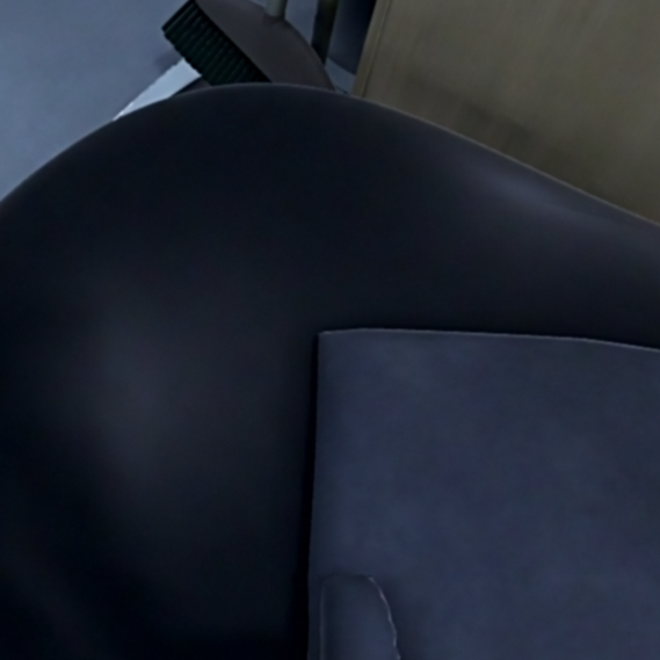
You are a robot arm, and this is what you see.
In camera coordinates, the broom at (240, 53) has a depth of 69.1 centimeters.
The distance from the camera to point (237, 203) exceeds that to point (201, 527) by 3.9 centimeters.
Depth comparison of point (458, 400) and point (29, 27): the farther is point (29, 27).
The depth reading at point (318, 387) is 13.0 centimeters.
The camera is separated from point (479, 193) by 17.5 centimeters.
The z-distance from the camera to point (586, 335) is 15.4 centimeters.
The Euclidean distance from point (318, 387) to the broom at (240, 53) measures 63.6 centimeters.
